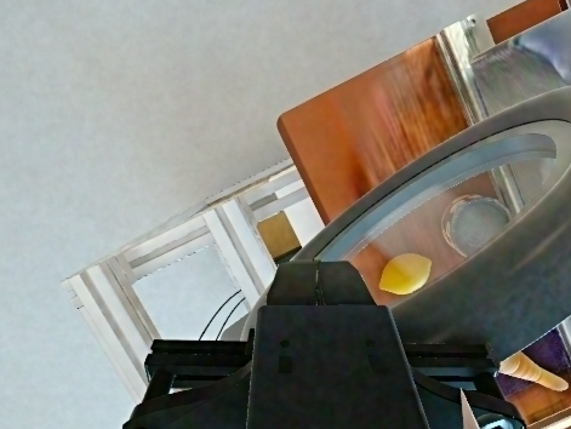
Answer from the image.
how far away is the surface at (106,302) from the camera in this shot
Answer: 17.9in.
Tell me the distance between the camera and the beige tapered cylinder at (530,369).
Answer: 17.7in.
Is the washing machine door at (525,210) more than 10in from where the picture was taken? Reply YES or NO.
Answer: NO.
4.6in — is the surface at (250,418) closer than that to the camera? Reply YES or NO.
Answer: YES.
